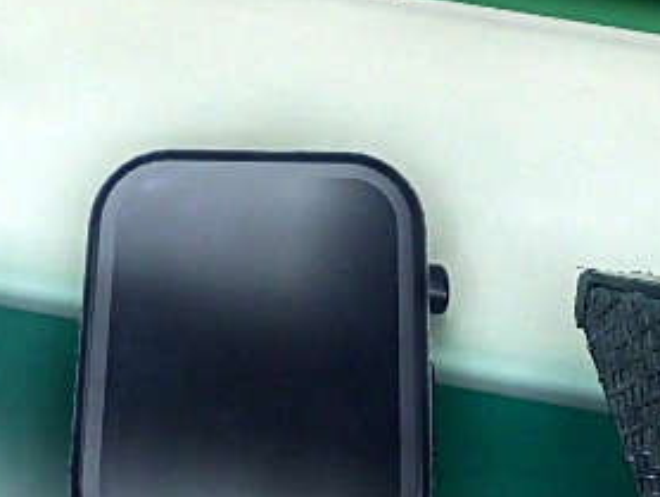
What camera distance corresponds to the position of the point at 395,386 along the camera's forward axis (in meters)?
0.088

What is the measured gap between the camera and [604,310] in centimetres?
6.9

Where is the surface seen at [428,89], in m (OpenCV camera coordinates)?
(0.013, -0.021, 0.106)

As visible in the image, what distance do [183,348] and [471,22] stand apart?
0.190 feet

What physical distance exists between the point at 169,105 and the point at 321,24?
0.023 metres

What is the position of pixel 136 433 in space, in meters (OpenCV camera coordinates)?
(-0.021, 0.020, 0.086)

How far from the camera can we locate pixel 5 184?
0.101 m

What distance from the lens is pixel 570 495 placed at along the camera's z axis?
9.9 cm

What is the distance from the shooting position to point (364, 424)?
0.285ft

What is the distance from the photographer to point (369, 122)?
10.5cm

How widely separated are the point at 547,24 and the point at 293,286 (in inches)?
2.04

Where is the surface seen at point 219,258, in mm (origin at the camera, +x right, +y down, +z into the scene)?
(-12, 1, 89)

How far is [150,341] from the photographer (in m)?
0.087

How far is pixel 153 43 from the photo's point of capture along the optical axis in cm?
10.5

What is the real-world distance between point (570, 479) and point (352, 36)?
62 mm

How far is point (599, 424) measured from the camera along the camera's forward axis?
0.330 feet

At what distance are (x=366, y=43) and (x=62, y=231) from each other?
0.047 m
